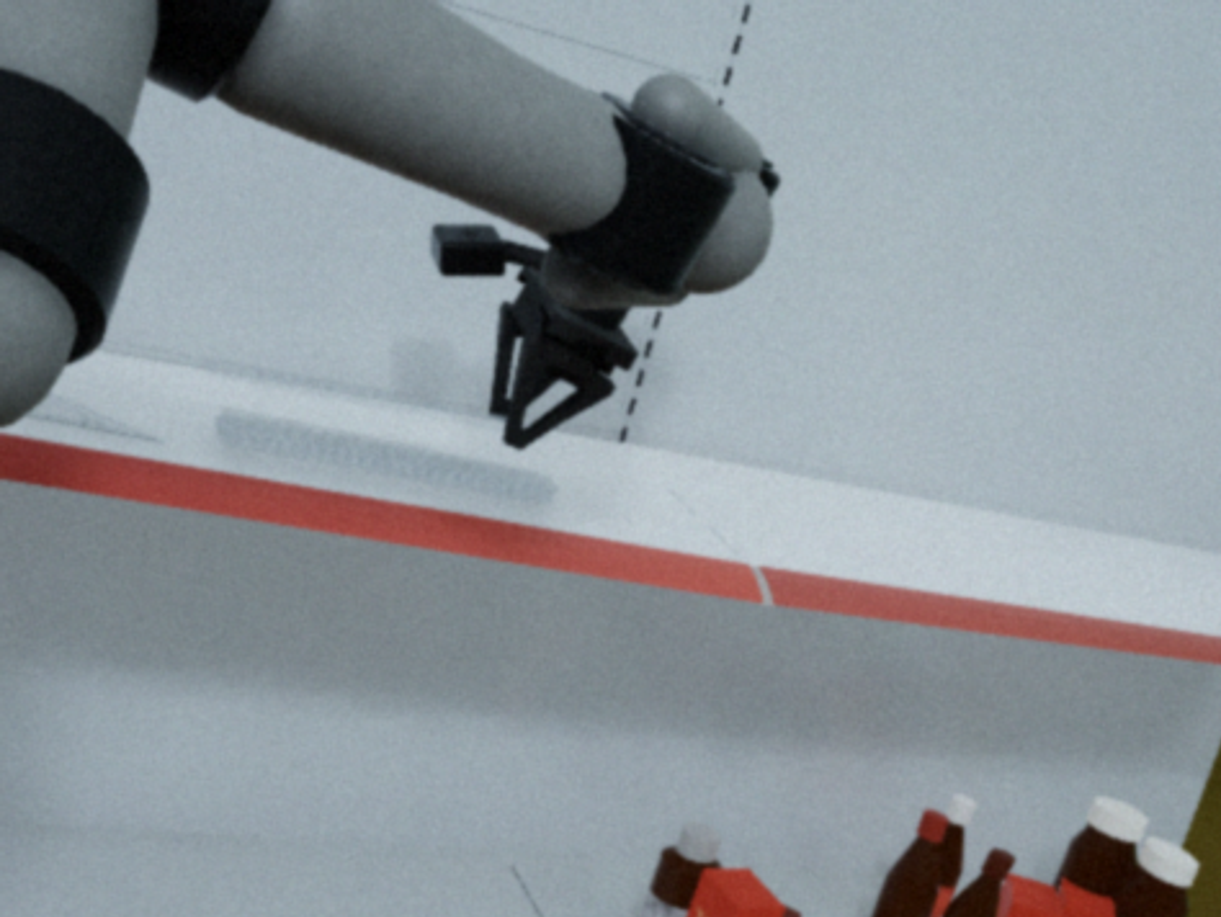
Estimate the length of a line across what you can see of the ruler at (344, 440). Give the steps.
Actual size ≈ 22.3 cm
Edges: (224, 415), (556, 484)
Size in pixels = √((556 − 224)² + (484 − 415)²) = 339 px
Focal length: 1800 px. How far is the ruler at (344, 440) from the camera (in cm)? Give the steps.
Distance from the camera = focal length × actual size ÷ size in pixels = 1800 × 22.3 ÷ 339 = 118.4 cm
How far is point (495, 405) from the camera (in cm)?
123.8
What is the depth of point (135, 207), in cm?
61.3
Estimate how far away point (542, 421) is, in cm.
120.0
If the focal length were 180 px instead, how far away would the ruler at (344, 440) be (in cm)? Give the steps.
Distance from the camera = focal length × actual size ÷ size in pixels = 180 × 22.3 ÷ 339 = 11.8 cm
